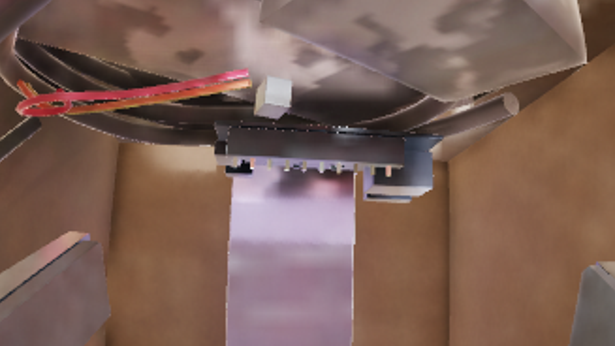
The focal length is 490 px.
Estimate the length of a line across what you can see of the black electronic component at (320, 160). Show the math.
Physical span ≈ 6.9 cm
Edge pixels: (214, 152), (432, 169)
Span in pixels = sqrt((432 - 214)^2 + (169 - 152)^2) = 219 px
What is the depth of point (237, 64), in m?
0.118
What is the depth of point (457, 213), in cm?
29.3
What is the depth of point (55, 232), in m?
0.192
